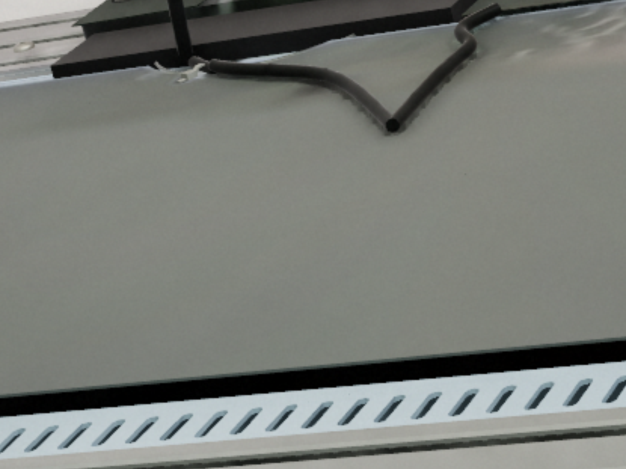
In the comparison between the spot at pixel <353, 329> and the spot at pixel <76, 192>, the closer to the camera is the spot at pixel <353, 329>.
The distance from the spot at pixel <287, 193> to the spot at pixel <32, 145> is 17.6 cm.
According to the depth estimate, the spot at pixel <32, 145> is 123.2 cm from the camera.
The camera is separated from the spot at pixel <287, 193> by 108.7 cm.
